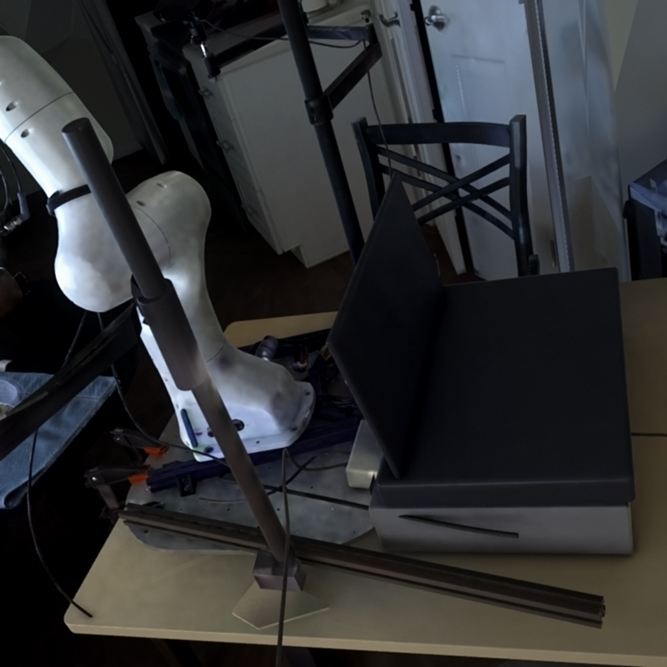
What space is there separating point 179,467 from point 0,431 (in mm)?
560

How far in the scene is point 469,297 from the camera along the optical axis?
1.18 metres

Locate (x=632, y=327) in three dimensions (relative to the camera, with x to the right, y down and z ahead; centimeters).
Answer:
(46.5, -1.0, 121.4)

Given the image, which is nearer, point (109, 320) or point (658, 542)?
point (658, 542)

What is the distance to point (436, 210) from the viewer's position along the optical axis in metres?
1.91

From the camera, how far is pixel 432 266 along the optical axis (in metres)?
1.18

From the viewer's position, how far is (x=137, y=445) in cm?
129.8

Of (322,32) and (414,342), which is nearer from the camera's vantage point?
(414,342)

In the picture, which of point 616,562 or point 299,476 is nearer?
point 616,562

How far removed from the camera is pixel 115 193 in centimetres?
67.6

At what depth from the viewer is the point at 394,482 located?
3.006ft

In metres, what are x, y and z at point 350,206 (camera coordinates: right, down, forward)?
(0.029, -0.211, 1.297)

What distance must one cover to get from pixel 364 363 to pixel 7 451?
384mm

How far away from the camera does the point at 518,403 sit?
37.97 inches

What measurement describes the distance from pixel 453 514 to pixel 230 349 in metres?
0.43

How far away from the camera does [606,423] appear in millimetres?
898

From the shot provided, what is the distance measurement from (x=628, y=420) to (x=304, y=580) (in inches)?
17.08
